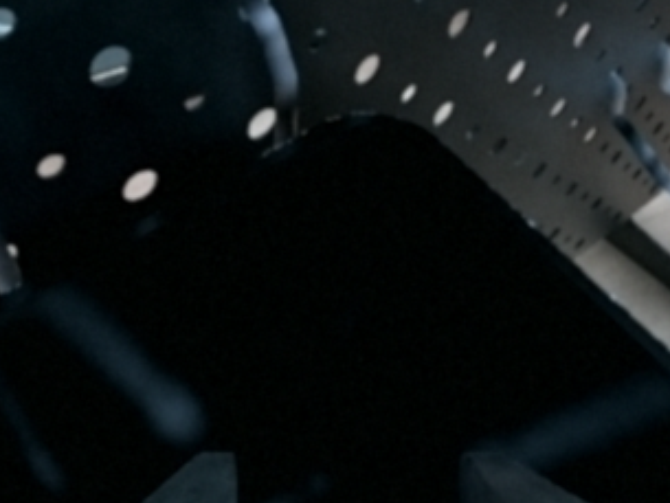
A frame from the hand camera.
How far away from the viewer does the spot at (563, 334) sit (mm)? Close to 117 millimeters.
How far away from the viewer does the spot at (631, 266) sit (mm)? Close to 350 millimeters.
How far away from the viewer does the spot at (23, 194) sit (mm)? Close to 104 millimeters.
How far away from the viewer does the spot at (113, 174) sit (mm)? Close to 113 millimeters.
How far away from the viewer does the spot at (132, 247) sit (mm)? Close to 106 millimeters.
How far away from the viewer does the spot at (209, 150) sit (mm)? Close to 125 millimeters.
